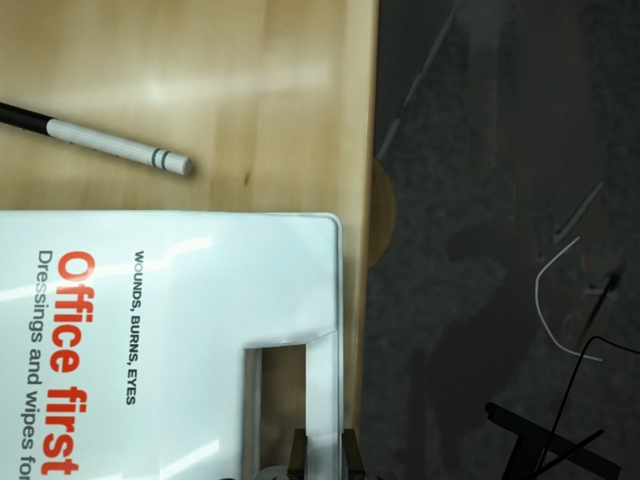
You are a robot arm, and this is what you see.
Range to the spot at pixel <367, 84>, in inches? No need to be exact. Its depth is about 8 in.
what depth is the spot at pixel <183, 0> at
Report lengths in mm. About 212 mm.
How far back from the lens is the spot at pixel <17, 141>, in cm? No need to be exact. The spot at pixel <17, 141> sits about 20 cm away.
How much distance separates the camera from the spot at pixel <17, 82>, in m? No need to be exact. Close to 0.21 m.
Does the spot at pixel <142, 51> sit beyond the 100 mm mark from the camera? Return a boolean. True
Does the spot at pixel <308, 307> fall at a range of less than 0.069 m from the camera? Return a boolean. False
